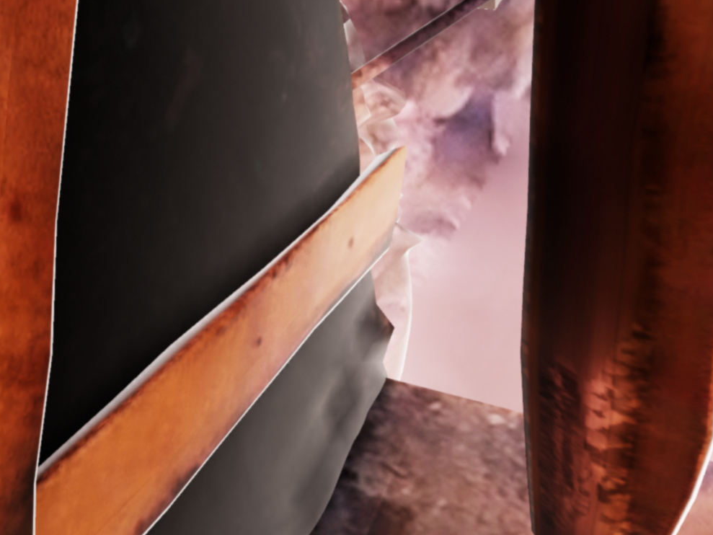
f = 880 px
[request] Tell me the distance from the viewpoint to the long plank at (x=136, y=475). (in cm)
[reply] about 35.2 cm
[request] Please report the distance between the lens and the wooden slab at (x=609, y=112). (in cm)
[reply] about 24.0 cm
[request] What is the depth separation between the surface at (x=581, y=495) and the surface at (x=265, y=300), the farther of the two, in cm?
[reply] about 7.5 cm
[request] I wonder if the surface at (x=505, y=500) is further away from the camera than the surface at (x=58, y=476).
[reply] yes
[request] which of the surface at (x=649, y=245) and the surface at (x=364, y=312) does the camera see from farther away
[reply] the surface at (x=364, y=312)
